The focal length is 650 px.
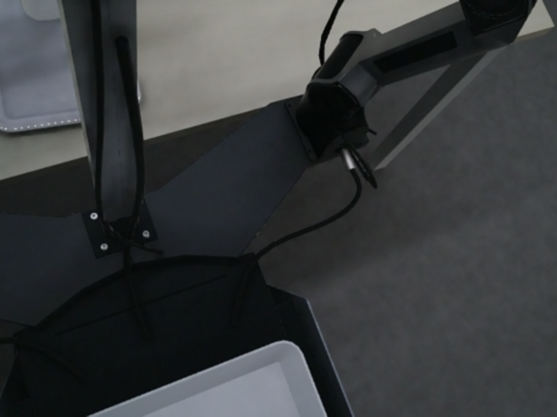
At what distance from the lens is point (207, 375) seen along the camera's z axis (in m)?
0.746

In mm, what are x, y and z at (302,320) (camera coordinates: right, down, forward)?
(32, 153, 877)

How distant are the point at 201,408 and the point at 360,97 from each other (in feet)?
1.335

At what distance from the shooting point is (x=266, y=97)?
3.029 feet

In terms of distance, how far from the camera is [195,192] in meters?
0.824

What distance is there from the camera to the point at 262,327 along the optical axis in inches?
31.93

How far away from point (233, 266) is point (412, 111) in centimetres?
78.2

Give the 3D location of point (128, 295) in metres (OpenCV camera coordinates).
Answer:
(-0.181, 0.105, 0.788)

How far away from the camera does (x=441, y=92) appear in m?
1.320

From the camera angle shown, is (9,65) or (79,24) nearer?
(79,24)

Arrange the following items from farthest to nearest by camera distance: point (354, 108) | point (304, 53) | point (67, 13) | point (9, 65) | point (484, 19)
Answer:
point (304, 53)
point (9, 65)
point (354, 108)
point (484, 19)
point (67, 13)

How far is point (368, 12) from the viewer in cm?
99.7

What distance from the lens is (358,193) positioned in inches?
33.21

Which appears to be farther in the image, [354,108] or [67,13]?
[354,108]

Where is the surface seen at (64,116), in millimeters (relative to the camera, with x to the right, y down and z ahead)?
(-279, -120, 856)

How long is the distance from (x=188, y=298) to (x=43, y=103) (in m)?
0.320

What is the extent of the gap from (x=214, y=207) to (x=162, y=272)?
0.103 metres

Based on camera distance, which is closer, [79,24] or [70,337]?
[79,24]

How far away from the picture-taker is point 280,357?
791mm

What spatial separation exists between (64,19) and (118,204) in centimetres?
34.4

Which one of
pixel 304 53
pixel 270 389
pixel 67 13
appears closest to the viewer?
pixel 67 13

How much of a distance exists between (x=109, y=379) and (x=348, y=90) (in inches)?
16.96

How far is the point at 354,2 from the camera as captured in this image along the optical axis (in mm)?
997
